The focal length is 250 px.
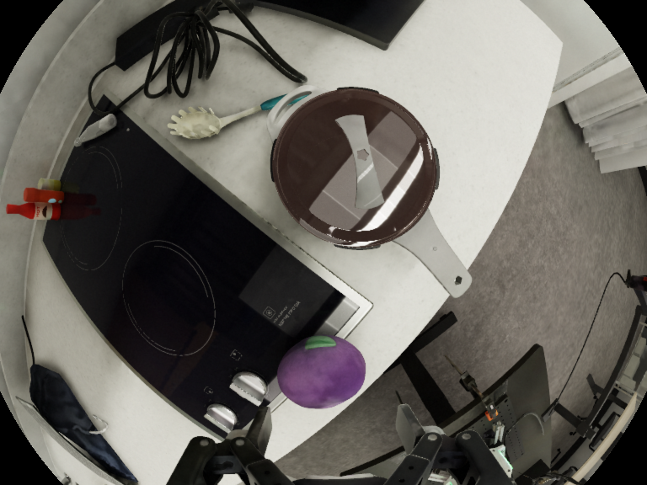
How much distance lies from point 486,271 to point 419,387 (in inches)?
29.46

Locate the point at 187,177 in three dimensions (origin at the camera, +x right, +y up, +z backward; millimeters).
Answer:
(-145, 70, -228)

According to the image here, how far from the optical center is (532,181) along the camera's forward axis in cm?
110.4

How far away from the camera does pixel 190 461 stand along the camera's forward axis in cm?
6.8

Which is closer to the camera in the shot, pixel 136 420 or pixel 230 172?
pixel 230 172

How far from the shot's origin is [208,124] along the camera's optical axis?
22.5 cm

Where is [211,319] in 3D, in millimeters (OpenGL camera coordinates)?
(-121, -83, -238)

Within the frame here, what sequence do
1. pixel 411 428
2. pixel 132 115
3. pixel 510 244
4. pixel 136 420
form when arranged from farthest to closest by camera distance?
1. pixel 510 244
2. pixel 136 420
3. pixel 132 115
4. pixel 411 428

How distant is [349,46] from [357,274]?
263mm

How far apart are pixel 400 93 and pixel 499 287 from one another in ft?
4.506

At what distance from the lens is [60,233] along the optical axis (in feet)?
0.753

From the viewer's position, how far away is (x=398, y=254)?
0.240 metres

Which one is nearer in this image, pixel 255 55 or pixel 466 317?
pixel 255 55

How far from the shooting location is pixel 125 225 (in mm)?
230

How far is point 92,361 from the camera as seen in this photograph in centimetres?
24.9

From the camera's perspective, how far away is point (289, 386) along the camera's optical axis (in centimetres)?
18.5

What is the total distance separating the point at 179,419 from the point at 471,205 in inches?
19.27
